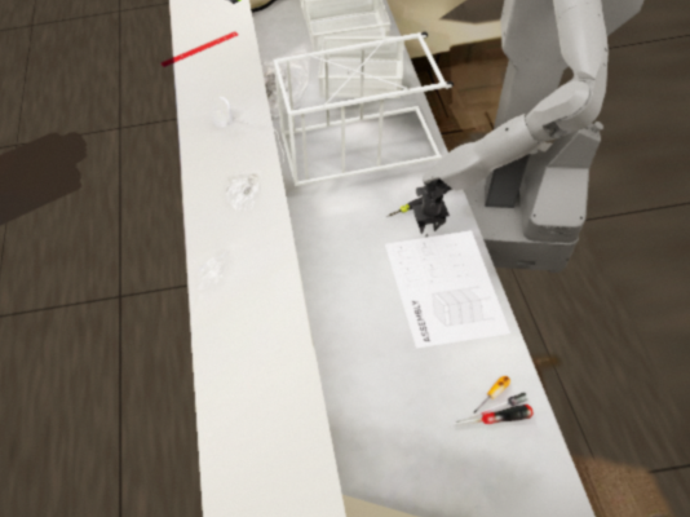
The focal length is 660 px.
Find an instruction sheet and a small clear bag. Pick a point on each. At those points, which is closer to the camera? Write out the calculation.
Instruction sheet: pixel (451, 282), depth ≈ 208.0 cm
Small clear bag: pixel (213, 270), depth ≈ 177.7 cm
Comparison: 177.7 < 208.0
Closer to the camera: small clear bag
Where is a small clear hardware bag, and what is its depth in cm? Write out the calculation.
Location: (239, 199)
Opposite edges: (224, 191), (259, 191)
Apparent span = 259 − 224 = 35 px
Real span ≈ 10.3 cm
Depth = focal length × real span ÷ apparent span = 660 × 10.3 ÷ 35 = 194.2 cm
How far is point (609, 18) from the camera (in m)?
2.069
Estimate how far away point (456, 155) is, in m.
1.904
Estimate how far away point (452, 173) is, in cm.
189.5
